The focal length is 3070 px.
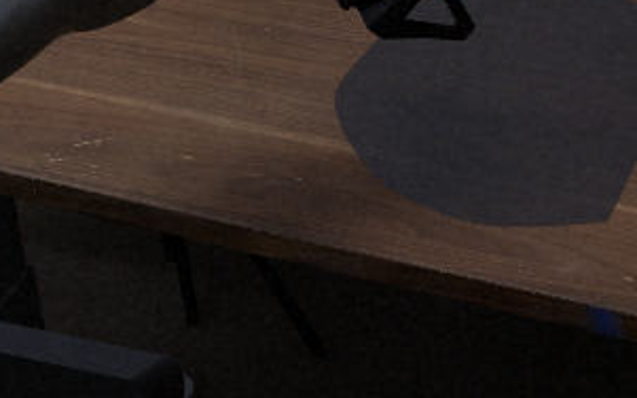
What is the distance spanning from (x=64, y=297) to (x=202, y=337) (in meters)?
0.191

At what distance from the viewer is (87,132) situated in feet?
7.733

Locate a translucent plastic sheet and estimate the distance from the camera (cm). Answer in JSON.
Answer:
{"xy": [470, 123], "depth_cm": 231.8}

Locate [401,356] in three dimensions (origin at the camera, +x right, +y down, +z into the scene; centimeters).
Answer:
(9.4, 17.9, 347.9)

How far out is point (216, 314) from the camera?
11.718 ft

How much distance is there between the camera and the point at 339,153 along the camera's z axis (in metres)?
2.305

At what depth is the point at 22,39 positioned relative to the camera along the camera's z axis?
2.016 metres

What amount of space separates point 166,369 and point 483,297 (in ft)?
2.208

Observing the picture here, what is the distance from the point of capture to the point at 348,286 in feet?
11.784

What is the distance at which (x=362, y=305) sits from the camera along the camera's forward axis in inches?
140.16

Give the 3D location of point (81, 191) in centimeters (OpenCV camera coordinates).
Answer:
(-17.8, -0.6, 229.9)

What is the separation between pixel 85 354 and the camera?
5.036ft

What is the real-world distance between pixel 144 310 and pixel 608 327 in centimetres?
151.0

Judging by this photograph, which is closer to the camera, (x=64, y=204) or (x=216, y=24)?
(x=64, y=204)

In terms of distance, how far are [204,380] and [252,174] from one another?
47.54 inches

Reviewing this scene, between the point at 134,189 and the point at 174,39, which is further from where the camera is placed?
the point at 174,39

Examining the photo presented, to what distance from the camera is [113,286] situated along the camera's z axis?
3632mm
